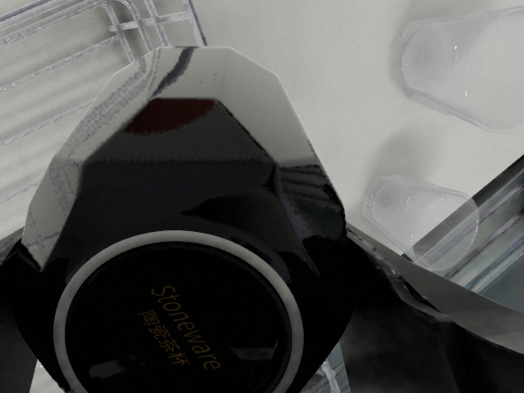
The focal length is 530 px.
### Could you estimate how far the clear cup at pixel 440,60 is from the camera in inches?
around 14.5 inches

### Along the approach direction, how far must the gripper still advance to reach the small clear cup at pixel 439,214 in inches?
around 6.8 inches

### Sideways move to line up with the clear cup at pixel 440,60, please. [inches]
right: 6.6 inches

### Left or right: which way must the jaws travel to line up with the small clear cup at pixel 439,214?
right

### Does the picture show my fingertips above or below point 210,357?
above

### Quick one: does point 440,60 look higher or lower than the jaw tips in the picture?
higher

